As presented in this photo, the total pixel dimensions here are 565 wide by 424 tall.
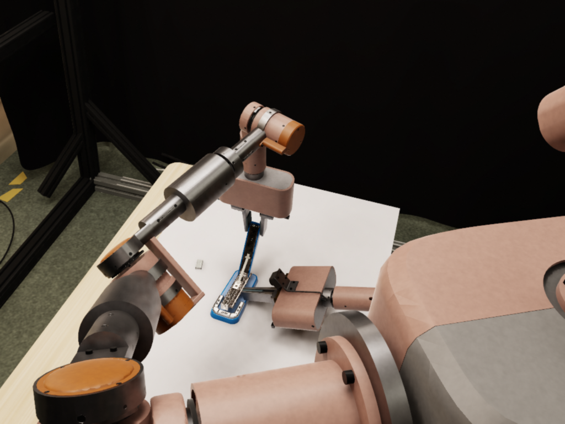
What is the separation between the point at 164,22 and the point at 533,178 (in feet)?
4.832

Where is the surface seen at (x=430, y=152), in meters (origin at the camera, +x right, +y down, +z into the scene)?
(0.559, -0.226, 2.255)

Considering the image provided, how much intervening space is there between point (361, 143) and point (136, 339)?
188.0 centimetres

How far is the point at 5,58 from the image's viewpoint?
1.820 meters

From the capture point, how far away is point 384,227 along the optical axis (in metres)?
1.408

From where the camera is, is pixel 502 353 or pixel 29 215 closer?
pixel 502 353

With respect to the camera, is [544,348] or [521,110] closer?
[544,348]

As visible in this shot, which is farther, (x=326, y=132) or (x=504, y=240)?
(x=326, y=132)

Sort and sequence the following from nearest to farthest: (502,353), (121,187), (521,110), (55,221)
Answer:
(502,353)
(521,110)
(55,221)
(121,187)

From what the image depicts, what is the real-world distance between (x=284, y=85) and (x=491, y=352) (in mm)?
1930

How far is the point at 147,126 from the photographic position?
8.173 ft

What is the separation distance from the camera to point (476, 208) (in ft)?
7.656

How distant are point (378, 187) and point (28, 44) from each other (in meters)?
1.415

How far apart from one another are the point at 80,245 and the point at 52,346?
1.152 meters

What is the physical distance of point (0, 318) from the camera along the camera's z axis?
1907 millimetres

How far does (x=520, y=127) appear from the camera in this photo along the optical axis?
6.855 feet

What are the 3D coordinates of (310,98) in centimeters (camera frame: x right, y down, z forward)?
(10.4, -42.4, 223.6)

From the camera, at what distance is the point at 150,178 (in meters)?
2.348

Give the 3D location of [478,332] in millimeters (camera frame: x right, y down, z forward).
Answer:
(139, 85, 422)

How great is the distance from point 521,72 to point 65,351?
5.387 feet

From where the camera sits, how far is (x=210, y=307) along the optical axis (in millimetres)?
1171

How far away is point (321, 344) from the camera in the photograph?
486 mm

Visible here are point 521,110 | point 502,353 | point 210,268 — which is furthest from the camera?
point 521,110
